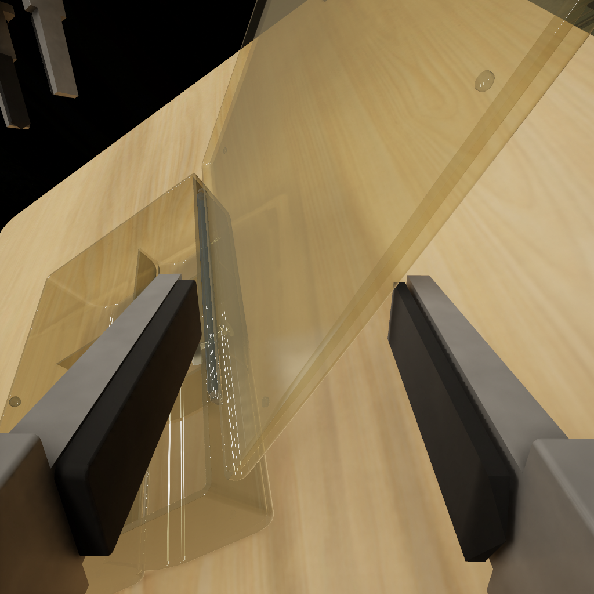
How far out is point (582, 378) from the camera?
12.7 centimetres

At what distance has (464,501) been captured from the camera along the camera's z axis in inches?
1.74

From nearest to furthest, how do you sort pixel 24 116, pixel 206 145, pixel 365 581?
pixel 365 581 → pixel 24 116 → pixel 206 145

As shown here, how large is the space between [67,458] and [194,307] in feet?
0.131

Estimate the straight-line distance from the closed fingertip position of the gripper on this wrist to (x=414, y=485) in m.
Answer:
0.086

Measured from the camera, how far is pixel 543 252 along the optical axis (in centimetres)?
15.5

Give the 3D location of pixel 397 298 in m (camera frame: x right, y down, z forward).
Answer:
(0.018, 0.000, 0.075)

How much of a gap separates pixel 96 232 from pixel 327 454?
0.335m

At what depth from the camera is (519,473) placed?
0.126 feet

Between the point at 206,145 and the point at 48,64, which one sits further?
the point at 206,145

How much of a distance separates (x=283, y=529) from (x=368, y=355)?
70mm

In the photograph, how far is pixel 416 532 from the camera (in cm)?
12.7

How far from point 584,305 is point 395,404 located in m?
0.069

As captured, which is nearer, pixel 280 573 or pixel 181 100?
pixel 280 573

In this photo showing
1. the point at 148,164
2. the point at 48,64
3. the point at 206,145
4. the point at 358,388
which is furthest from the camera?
the point at 148,164

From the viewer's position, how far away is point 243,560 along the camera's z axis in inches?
5.92

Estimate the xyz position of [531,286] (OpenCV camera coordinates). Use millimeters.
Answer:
(82, -4, 151)

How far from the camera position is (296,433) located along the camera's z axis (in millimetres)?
168

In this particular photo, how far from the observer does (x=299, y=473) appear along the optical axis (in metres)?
0.158

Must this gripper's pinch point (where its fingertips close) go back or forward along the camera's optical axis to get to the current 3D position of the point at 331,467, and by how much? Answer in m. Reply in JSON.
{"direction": "forward", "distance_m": 0.071}

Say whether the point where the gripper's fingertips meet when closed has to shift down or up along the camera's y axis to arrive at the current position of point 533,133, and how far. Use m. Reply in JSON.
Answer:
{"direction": "up", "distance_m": 0.074}

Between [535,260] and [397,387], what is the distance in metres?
0.068

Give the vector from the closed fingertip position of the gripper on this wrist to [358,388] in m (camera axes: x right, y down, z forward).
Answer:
(0.024, 0.033, 0.082)

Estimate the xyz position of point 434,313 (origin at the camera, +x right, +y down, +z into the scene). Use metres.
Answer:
(0.021, 0.003, 0.066)

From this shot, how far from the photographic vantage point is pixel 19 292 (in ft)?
1.368
